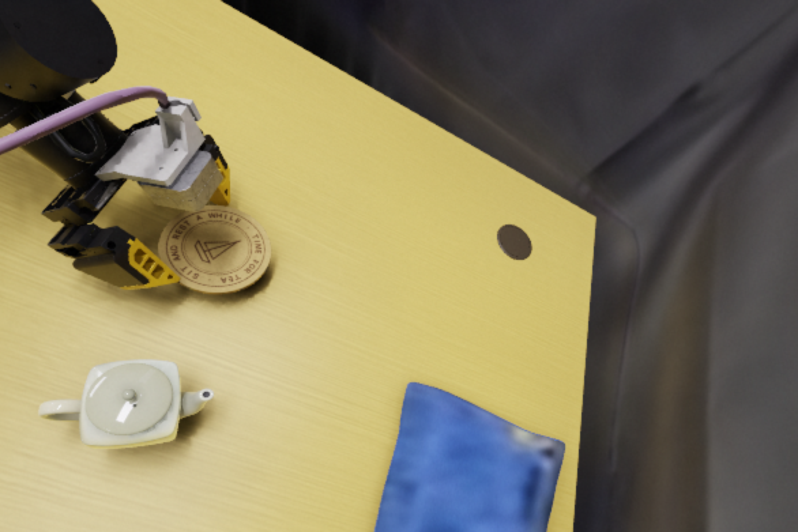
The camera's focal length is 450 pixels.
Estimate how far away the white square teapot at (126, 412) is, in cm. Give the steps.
Actual span ≈ 6.5 cm
Edges: (122, 360), (129, 447)
Apparent span = √((129 - 122)² + (447 - 360)²) = 87 px
Depth = focal length × actual span / apparent span = 450 × 6.5 / 87 = 33.6 cm
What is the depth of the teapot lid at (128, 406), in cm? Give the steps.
Actual span ≈ 5.2 cm
Edges: (128, 363), (128, 435)
Apparent span = 435 - 363 = 72 px
Depth = focal length × actual span / apparent span = 450 × 5.2 / 72 = 32.5 cm
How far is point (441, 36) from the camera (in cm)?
108.4
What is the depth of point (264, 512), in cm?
39.6
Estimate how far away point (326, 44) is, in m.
1.488
